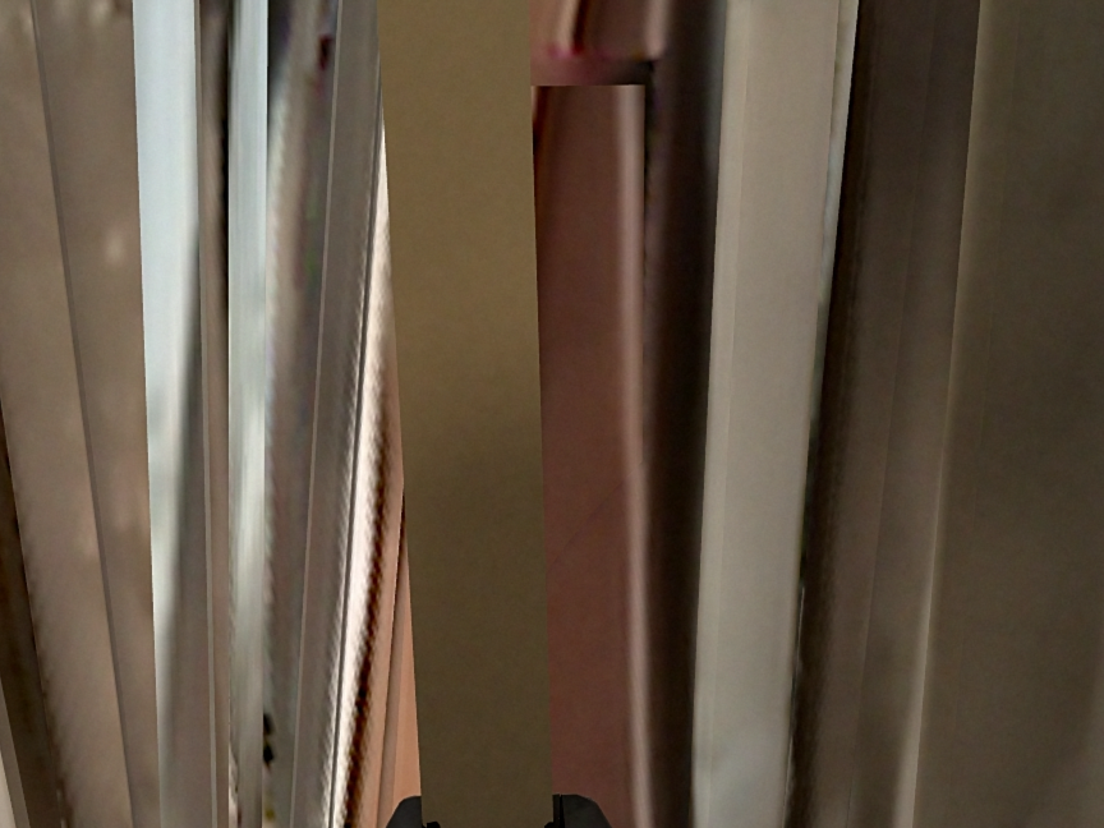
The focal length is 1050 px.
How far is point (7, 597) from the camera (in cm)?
22.0
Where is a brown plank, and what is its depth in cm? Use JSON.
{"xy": [1029, 654], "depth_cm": 20.4}
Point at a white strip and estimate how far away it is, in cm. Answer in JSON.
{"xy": [180, 712], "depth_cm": 18.3}
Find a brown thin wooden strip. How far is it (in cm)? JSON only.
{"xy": [492, 344], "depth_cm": 8.1}
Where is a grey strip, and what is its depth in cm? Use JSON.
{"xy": [763, 68], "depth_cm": 20.0}
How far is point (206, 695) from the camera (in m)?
0.183
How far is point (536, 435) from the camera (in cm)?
8.2
